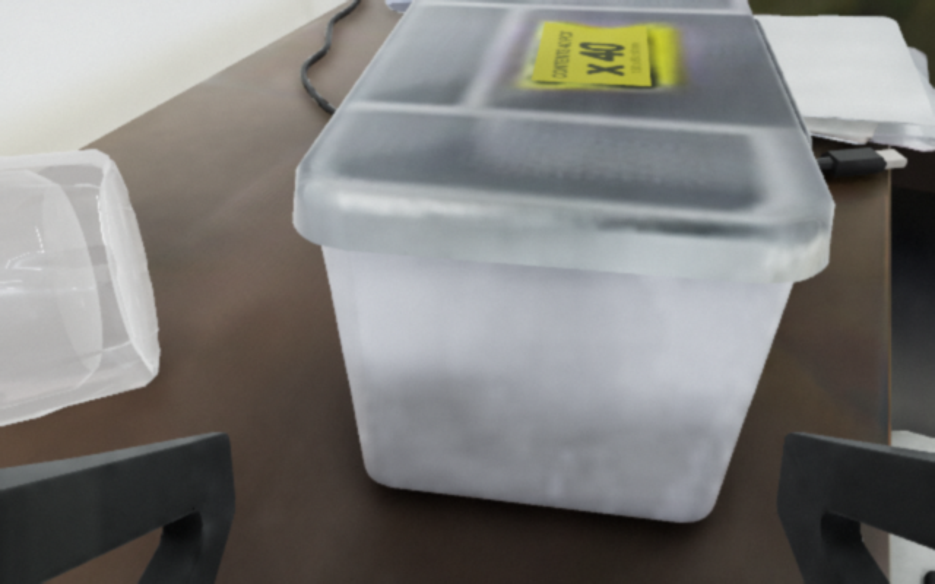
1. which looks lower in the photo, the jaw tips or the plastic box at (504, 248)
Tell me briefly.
In the photo, the jaw tips appear lower than the plastic box at (504, 248).
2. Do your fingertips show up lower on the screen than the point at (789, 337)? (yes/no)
Yes.
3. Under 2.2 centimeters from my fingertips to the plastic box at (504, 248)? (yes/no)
no
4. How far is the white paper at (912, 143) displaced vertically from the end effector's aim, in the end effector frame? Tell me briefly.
Estimate: 3.5 centimeters up.
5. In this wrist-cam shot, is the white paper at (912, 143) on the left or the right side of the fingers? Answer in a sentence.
I'd say right.
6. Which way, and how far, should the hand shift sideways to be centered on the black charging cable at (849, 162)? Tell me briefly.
About 13.9 centimeters to the right, I think.
